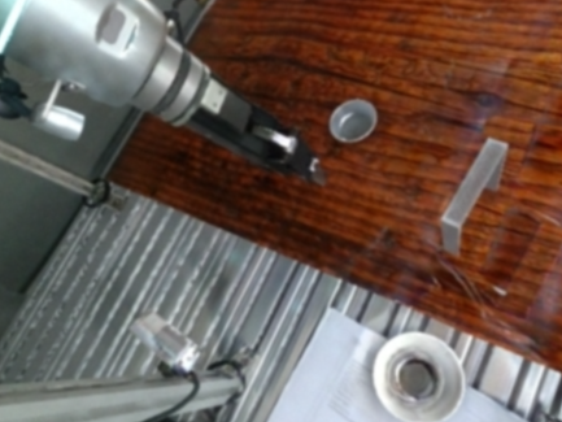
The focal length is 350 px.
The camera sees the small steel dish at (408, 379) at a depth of 15.4 inches.
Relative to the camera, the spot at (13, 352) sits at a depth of 28.5 inches.
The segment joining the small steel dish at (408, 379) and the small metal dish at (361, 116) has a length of 15.7 inches.
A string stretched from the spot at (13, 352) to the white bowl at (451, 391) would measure 30.2 inches.
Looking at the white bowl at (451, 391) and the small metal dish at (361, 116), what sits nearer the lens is the white bowl.
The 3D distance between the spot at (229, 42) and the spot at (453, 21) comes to 17.6 inches.
